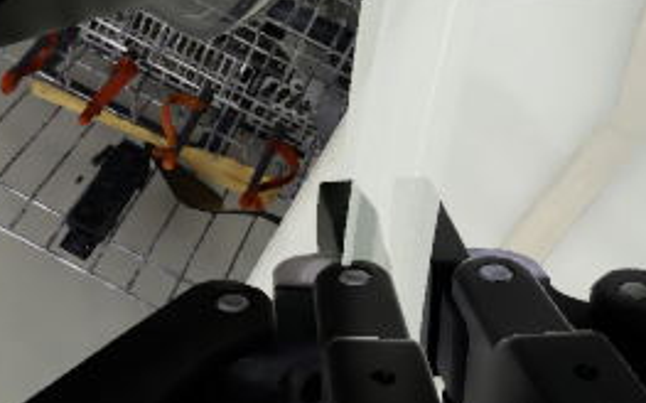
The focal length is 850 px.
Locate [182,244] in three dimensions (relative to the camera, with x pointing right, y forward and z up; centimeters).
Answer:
(-17.5, 104.8, -5.3)

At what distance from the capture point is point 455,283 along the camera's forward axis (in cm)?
13.0

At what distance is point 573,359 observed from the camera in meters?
0.104

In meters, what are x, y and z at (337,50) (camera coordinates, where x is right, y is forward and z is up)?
(0.012, 0.775, 0.138)

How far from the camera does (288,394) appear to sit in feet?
0.407

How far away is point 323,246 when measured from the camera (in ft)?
0.551

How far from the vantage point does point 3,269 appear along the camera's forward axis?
3.007ft

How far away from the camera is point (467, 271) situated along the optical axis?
0.426 feet

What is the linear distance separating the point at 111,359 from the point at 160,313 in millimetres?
12

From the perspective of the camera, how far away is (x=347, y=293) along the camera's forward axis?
4.86 inches

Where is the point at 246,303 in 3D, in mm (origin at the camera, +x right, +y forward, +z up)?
(-11, 120, -14)

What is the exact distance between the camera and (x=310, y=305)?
0.130m

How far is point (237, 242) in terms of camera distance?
1089 millimetres
